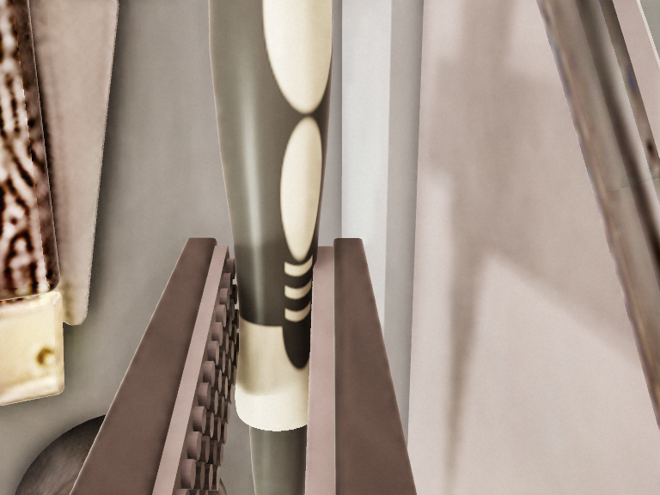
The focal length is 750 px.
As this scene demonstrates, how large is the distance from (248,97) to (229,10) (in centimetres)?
1.1

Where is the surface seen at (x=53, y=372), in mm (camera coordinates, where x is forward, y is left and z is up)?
(140, 52, -23)

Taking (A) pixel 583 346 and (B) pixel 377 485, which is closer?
(B) pixel 377 485

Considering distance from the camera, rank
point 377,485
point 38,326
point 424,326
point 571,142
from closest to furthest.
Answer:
1. point 377,485
2. point 571,142
3. point 38,326
4. point 424,326

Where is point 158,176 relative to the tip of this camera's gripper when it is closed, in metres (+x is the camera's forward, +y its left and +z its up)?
(0.030, 0.026, 0.023)

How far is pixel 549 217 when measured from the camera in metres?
0.122

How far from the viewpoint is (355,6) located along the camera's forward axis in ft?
0.510

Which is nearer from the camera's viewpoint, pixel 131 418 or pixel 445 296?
pixel 131 418

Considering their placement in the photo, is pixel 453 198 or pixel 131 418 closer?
pixel 131 418

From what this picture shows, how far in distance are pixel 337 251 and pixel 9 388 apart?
69mm

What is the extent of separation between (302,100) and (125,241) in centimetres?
6.7

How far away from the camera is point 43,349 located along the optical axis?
138 millimetres

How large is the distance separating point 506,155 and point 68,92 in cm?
7.8

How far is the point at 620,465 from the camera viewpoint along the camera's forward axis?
114mm

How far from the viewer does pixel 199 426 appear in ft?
0.281

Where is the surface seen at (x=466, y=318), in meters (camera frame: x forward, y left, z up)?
(0.150, -0.027, -0.014)

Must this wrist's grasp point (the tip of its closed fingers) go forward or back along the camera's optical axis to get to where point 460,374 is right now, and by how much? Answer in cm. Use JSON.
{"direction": "forward", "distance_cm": 3.5}

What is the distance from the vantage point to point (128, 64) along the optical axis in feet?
0.461

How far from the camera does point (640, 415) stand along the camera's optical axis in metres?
0.109

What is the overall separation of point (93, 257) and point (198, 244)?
0.043 m

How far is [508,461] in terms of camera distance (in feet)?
0.467

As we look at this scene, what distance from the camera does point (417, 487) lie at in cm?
18.1

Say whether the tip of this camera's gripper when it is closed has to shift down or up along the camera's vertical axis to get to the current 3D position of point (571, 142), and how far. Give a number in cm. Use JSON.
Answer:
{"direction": "up", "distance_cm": 2.5}

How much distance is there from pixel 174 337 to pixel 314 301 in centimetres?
2.0

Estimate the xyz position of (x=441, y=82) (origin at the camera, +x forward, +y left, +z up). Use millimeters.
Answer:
(147, -22, 32)

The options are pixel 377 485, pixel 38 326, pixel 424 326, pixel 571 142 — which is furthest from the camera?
pixel 424 326

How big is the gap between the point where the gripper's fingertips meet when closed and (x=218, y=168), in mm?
47
